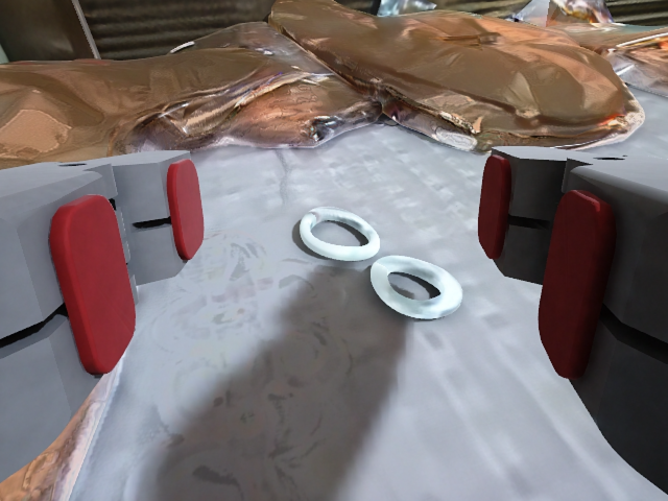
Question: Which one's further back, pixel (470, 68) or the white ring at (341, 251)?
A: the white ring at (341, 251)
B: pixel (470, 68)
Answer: B

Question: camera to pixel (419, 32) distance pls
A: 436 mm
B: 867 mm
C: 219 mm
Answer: A

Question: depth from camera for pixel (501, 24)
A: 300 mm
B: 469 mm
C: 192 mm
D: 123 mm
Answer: B

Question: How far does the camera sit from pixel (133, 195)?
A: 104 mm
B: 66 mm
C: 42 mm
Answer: A

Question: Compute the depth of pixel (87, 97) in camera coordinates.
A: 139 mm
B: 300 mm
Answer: B

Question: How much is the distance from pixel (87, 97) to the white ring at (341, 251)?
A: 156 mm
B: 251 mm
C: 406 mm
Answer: B

